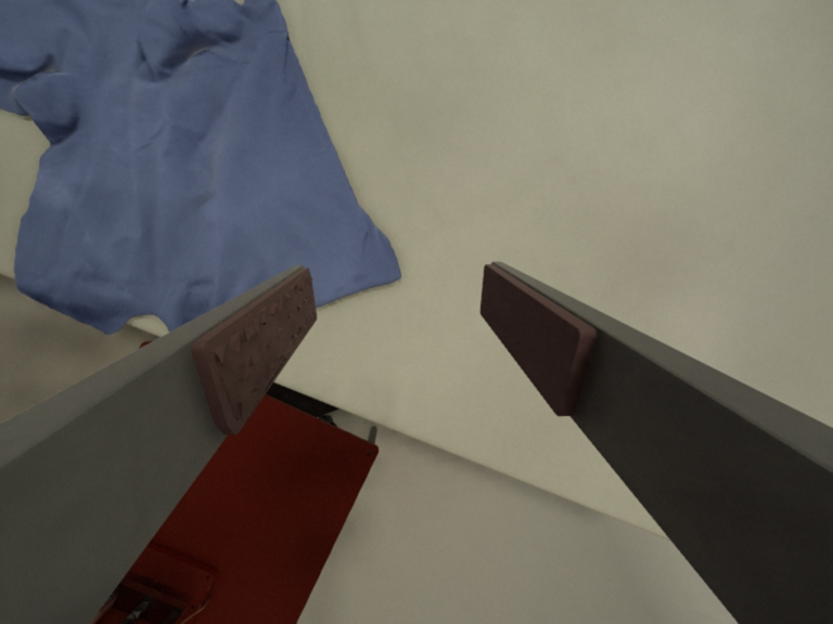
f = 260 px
| Cam view up-or-down from the tool axis for the spot at pixel (128,309) | down |
| the spot at pixel (320,231) left-right relation to gripper | left |
| gripper lateral delta to the spot at pixel (128,309) | left by 12.9 inches |
| the spot at pixel (187,250) fingertip range | 14.1 inches |
